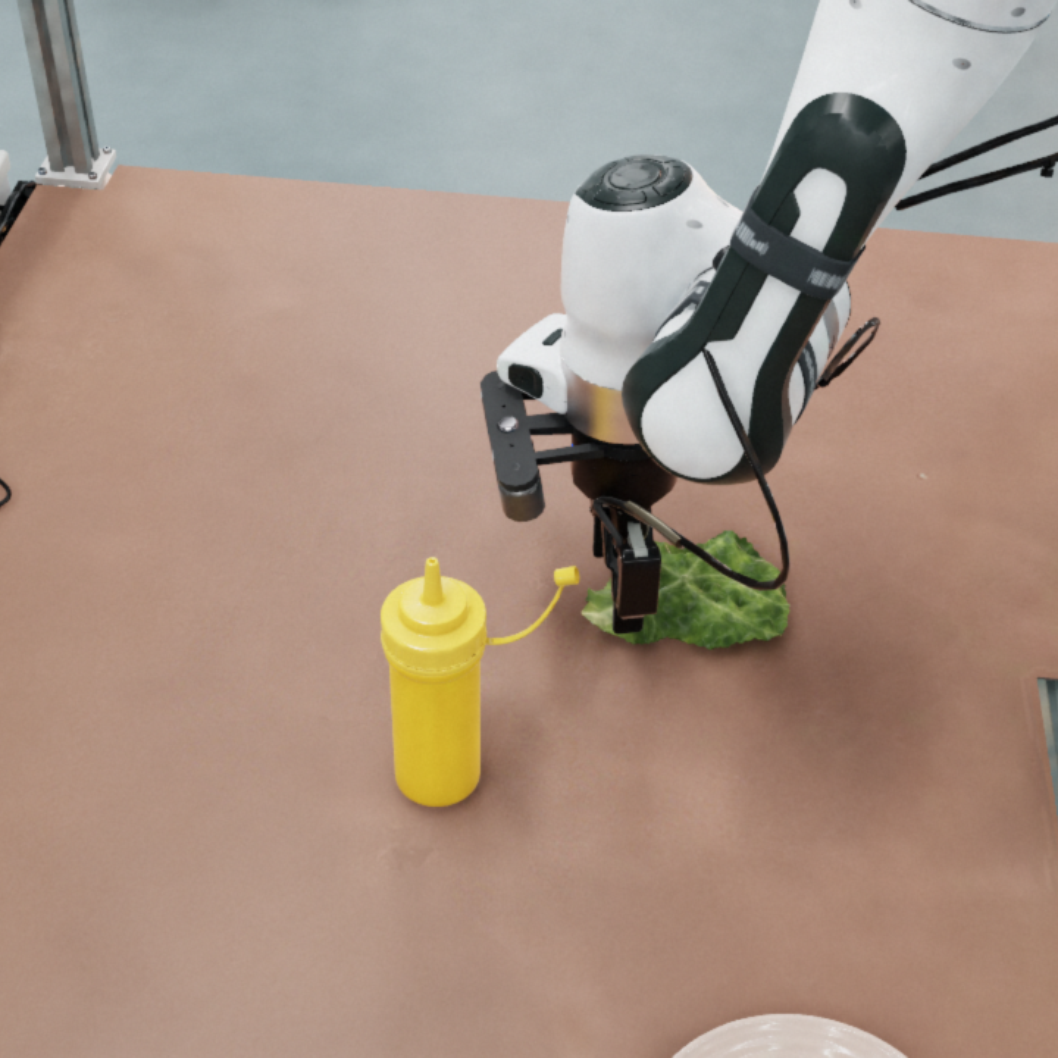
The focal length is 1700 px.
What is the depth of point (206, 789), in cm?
115.3
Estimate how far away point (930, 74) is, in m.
0.833
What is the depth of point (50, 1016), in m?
1.025
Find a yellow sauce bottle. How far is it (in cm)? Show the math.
Pixel: (425, 744)
Opposite edges: (392, 730), (480, 729)
Span in the image = sqrt((480 - 392)**2 + (730 - 729)**2) = 88 px
Actual span ~ 5.8 cm
Depth = focal length * actual span / span in the image = 1700 * 5.8 / 88 = 112.0 cm
